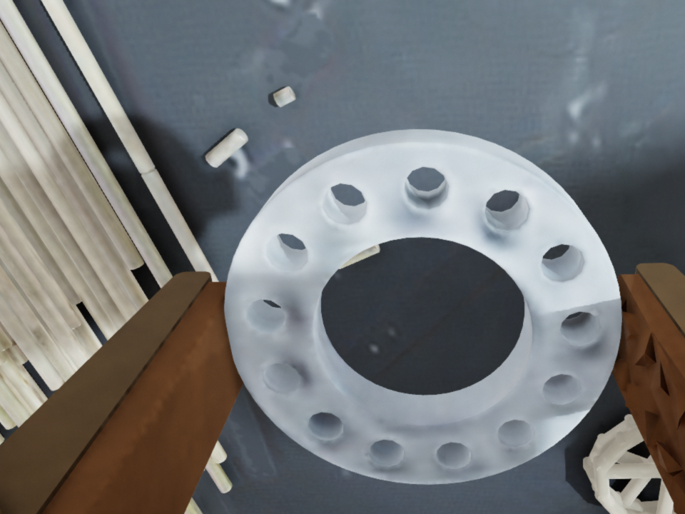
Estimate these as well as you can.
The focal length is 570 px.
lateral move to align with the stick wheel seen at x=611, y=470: right: 7 cm
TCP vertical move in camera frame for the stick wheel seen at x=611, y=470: down
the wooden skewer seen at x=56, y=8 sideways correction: left: 10 cm
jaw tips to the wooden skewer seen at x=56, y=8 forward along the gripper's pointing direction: 10 cm
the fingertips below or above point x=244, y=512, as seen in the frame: above
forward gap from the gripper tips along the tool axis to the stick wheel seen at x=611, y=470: 10 cm
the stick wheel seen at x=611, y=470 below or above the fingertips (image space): below
